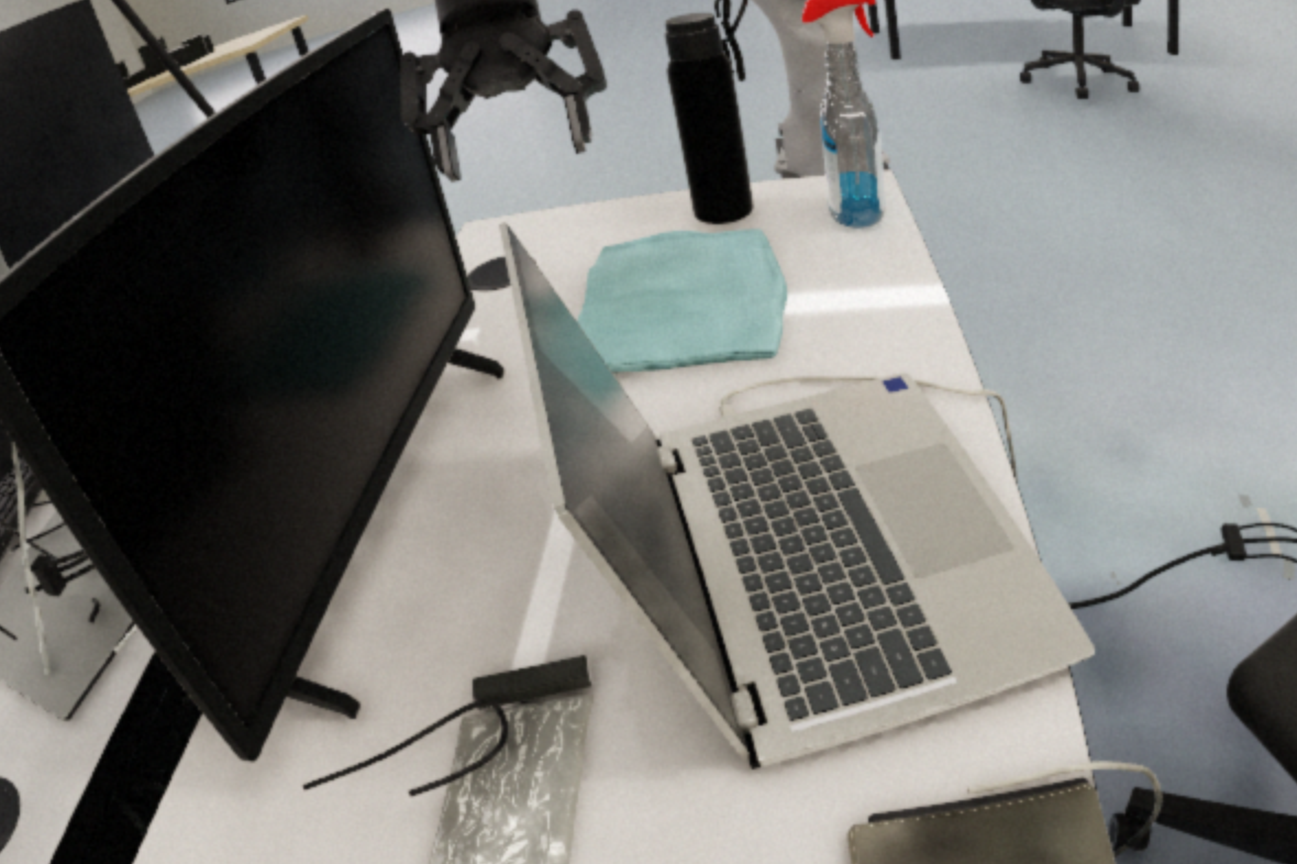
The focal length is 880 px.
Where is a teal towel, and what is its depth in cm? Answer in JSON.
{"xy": [708, 311], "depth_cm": 84.7}
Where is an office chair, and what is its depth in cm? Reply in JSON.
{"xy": [1282, 676], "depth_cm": 64.4}
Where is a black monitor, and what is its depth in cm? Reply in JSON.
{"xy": [247, 451], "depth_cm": 53.5}
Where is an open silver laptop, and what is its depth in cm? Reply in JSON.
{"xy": [759, 552], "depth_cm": 58.5}
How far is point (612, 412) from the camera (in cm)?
58.3
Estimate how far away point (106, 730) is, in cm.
61.7
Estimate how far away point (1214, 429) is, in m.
1.527
